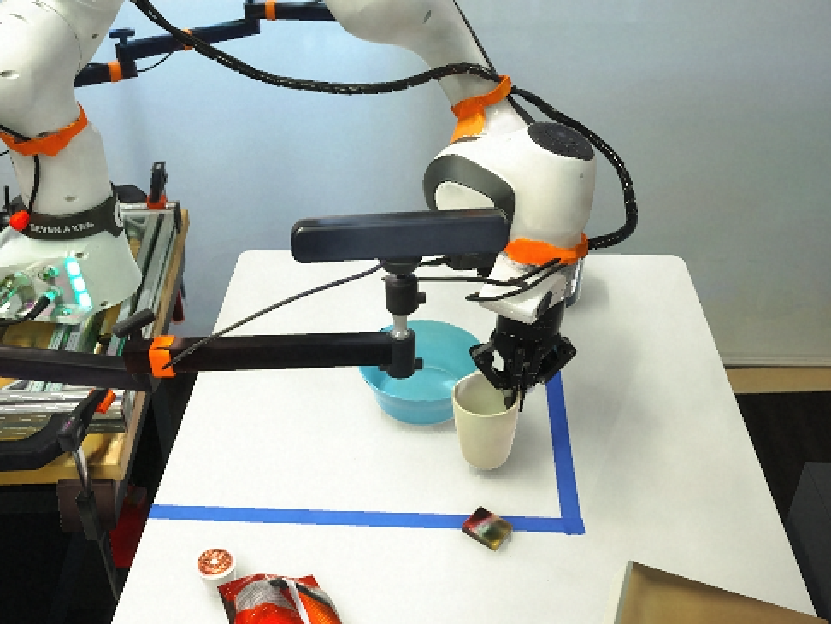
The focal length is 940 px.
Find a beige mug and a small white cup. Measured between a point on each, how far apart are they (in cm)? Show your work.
Beige mug: at (483, 423), depth ≈ 109.9 cm
Small white cup: at (212, 559), depth ≈ 101.6 cm
Difference in the image plane ≈ 33.2 cm
Depth difference = 109.9 - 101.6 = 8.3 cm
Total distance = sqrt(difference in the image plane^2 + depth difference^2) = sqrt(33.2^2 + 8.3^2) = 34.2 cm
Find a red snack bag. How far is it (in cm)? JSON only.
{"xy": [271, 614], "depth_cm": 92.4}
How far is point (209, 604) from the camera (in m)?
1.025
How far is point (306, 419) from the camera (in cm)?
126.7
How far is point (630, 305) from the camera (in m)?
1.478
